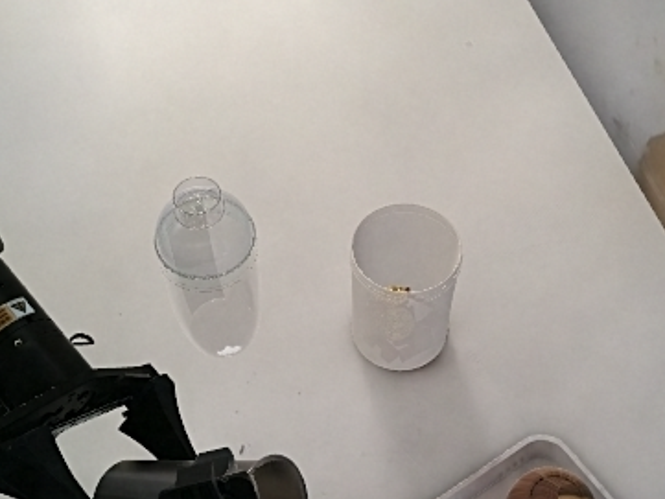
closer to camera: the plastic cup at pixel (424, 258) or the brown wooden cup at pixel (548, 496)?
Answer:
That would be the brown wooden cup.
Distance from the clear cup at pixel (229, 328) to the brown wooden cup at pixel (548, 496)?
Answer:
Best guess: 31.3 cm.
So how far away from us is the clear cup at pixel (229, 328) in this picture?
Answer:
Roughly 90.6 cm.
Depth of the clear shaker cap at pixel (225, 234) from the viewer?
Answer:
About 82.1 cm.
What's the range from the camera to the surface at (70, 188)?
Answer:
The surface at (70, 188) sits about 108.8 cm away.
